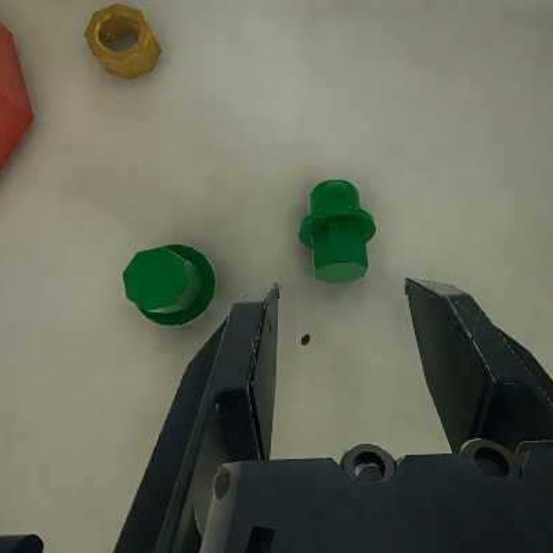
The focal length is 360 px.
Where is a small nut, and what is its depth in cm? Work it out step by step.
Pixel: (143, 58)
Opposite edges: (94, 56), (150, 28)
Span in pixels = sqrt((150 - 94)^2 + (56 - 28)^2) = 63 px
Physical span: about 2.3 cm
Depth = focal length * physical span / span in pixels = 360 * 2.3 / 63 = 13.1 cm
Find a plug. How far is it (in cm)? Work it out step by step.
Pixel: (344, 226)
Opposite edges: (337, 179), (337, 283)
Span in pixels = 283 - 179 = 104 px
Physical span: about 3.4 cm
Depth = focal length * physical span / span in pixels = 360 * 3.4 / 104 = 11.8 cm
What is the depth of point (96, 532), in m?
0.12
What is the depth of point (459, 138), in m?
0.14
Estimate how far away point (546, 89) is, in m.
0.14
